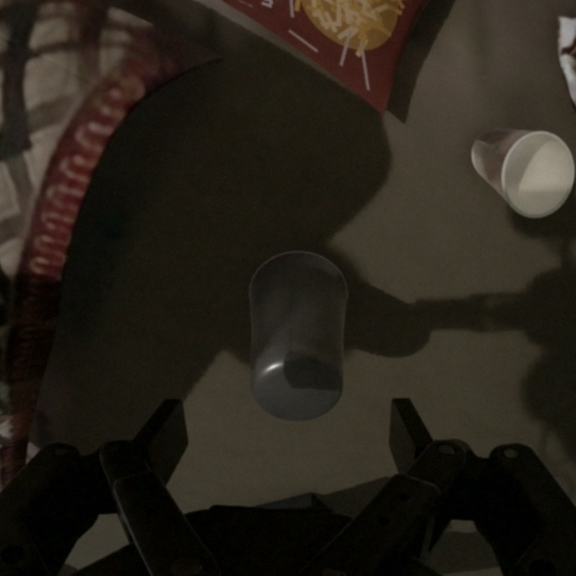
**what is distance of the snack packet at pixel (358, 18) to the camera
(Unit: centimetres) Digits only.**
17.6

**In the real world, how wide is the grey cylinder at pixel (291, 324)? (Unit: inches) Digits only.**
2.2

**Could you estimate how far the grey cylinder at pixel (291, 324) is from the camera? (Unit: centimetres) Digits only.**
22.3

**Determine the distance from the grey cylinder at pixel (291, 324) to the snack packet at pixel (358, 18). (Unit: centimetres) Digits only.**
17.9

